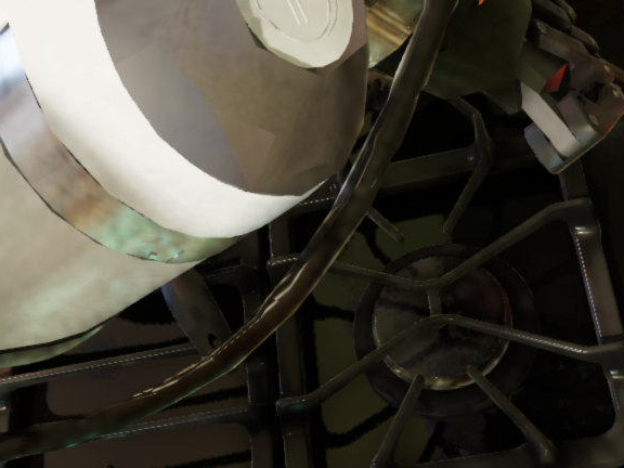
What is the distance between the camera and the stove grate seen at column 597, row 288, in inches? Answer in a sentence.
The camera is separated from the stove grate seen at column 597, row 288 by 25 inches.
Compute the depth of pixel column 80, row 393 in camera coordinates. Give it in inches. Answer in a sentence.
The camera's distance to pixel column 80, row 393 comes out to 29 inches.
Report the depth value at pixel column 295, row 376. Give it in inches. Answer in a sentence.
In camera coordinates, pixel column 295, row 376 has a depth of 26 inches.
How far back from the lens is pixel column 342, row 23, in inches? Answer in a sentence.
The range from the camera to pixel column 342, row 23 is 10 inches.
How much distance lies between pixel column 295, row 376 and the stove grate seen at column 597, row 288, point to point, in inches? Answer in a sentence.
The distance from pixel column 295, row 376 to the stove grate seen at column 597, row 288 is 8 inches.
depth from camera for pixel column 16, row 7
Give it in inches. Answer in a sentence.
The camera is separated from pixel column 16, row 7 by 10 inches.
